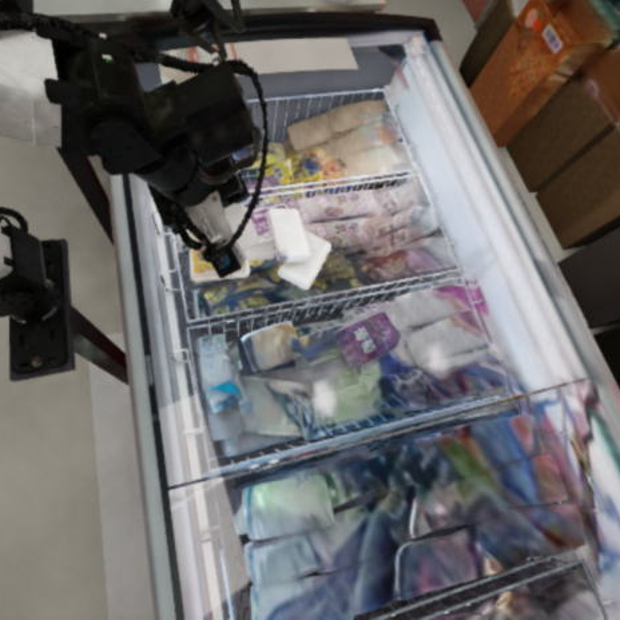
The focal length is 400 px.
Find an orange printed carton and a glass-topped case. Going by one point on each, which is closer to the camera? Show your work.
Orange printed carton: pixel (564, 18), depth ≈ 160.7 cm
Glass-topped case: pixel (515, 203), depth ≈ 80.8 cm
Compare the depths: 80.8 < 160.7
Answer: glass-topped case
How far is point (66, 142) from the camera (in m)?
0.297
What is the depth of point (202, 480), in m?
0.556
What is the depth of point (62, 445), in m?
1.255
